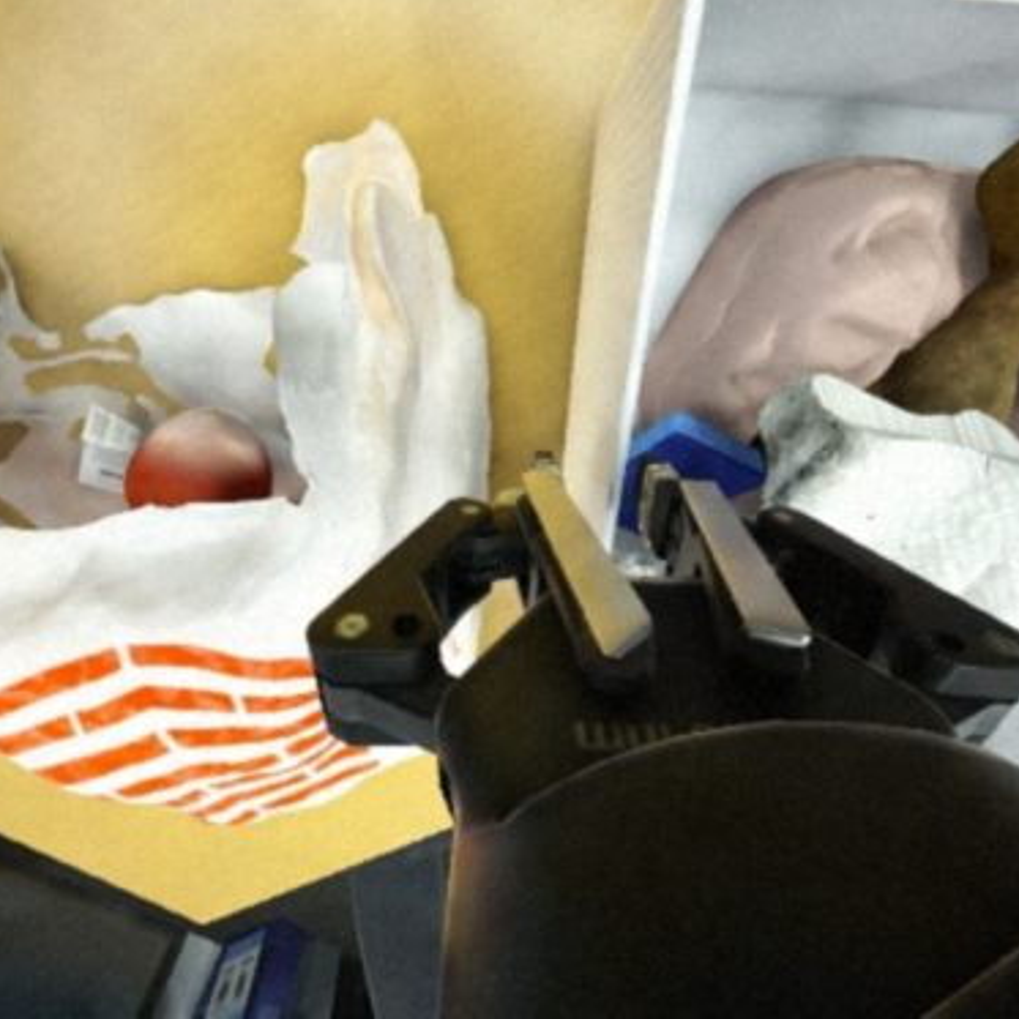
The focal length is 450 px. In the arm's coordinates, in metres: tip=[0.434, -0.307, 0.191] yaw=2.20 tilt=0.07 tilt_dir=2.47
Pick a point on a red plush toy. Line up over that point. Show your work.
Red plush toy: at (214, 465)
Where the gripper would land: (545, 383)
Gap right in the image ~ -0.185 m
Gap up in the image ~ -0.033 m
Image right, in the arm's axes = (cos(yaw), sin(yaw)) = (cos(2.20), sin(2.20)) = (-0.589, 0.808)
Image up, in the arm's axes = (-sin(yaw), cos(yaw)) = (-0.808, -0.589)
Move = gap right * image right + gap up * image up = -0.185 * (-0.589, 0.808) + (-0.033) * (-0.808, -0.589) = (0.136, -0.130) m
Goal = tip + move = (0.434, -0.307) + (0.136, -0.130) = (0.570, -0.437) m
Distance to move = sqrt(0.136**2 + (-0.130)**2) = 0.188 m
Lined up before the move (within 0.02 m)? 0.188 >= 0.02, so no
